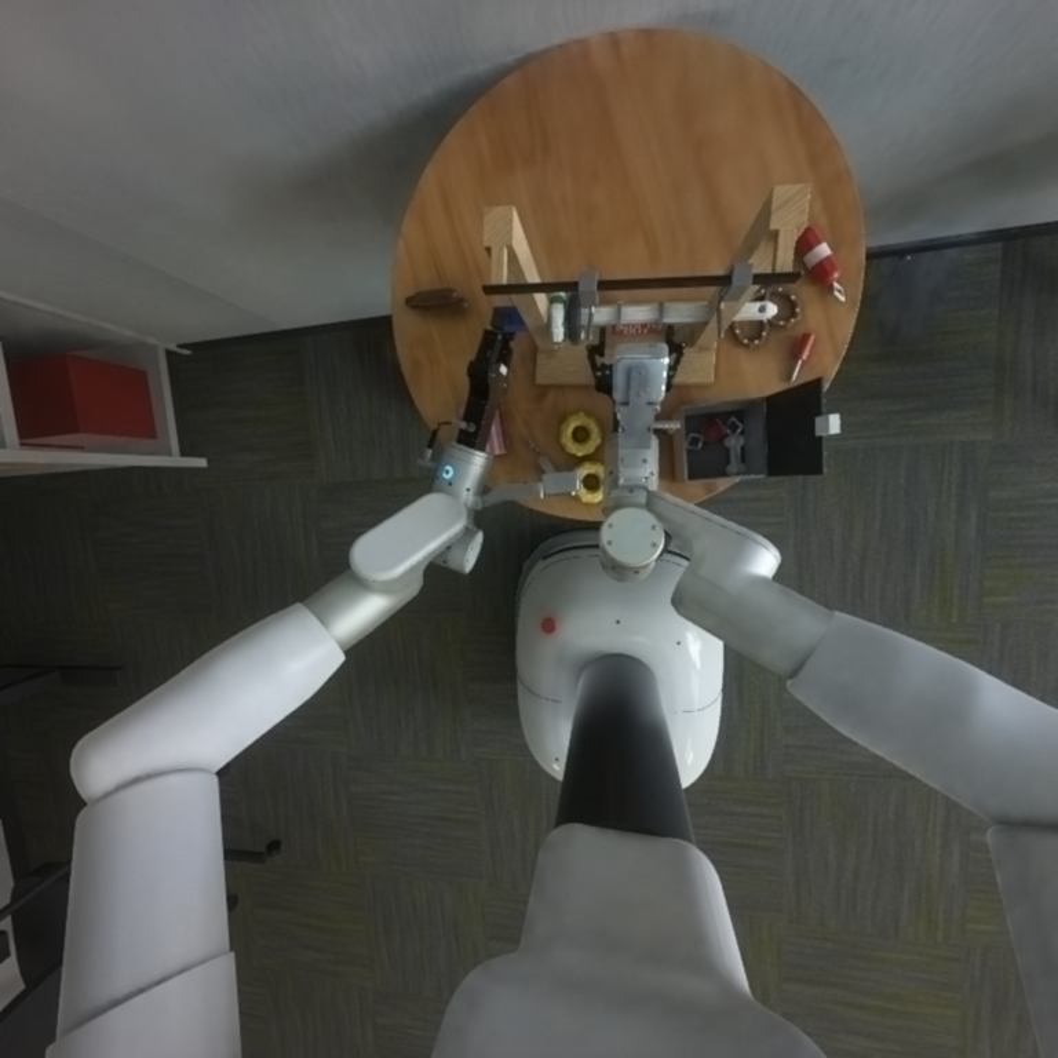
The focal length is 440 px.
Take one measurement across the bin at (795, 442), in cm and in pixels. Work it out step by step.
Actual size: about 9.0 cm
Edges: (753, 398), (758, 477)
Size in pixels = sqrt((758 - 753)^2 + (477 - 398)^2) = 79 px
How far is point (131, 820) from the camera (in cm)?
30.3
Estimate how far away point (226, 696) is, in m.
0.360
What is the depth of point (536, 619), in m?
1.008
